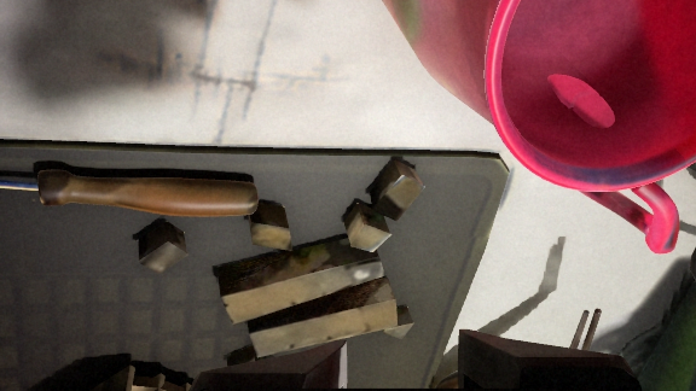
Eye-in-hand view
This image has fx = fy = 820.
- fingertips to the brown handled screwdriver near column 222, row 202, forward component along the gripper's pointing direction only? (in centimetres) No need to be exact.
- Close to 12 cm.
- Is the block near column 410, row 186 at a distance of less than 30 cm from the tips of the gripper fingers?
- Yes.
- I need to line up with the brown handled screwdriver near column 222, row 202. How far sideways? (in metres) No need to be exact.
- Approximately 0.07 m to the left.
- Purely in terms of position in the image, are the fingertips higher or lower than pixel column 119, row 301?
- The fingertips are lower in the image.
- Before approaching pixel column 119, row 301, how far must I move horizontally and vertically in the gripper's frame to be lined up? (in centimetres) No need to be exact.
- The gripper should go 12 cm to the left and 4 cm down.
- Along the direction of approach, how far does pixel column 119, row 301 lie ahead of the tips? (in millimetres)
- Close to 137 mm.
